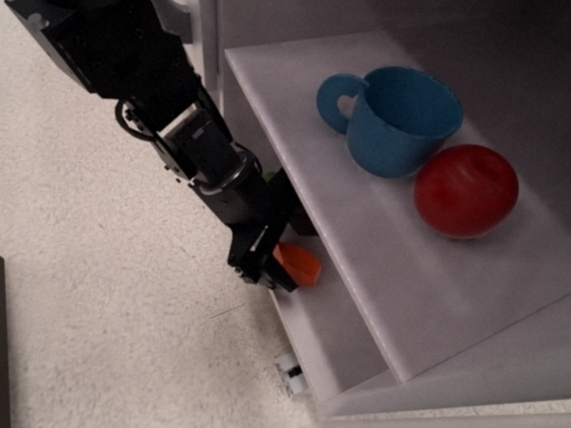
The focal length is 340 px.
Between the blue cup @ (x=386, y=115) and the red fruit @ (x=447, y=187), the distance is 7.9 cm.
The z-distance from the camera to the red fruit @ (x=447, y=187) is 15.5 cm.
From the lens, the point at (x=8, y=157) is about 47.1 cm away.
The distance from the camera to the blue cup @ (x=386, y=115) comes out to 21.5 cm.
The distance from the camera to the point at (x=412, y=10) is 28.5 cm.
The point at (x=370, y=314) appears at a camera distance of 15.4 cm.
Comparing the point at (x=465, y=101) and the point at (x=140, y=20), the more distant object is the point at (x=465, y=101).
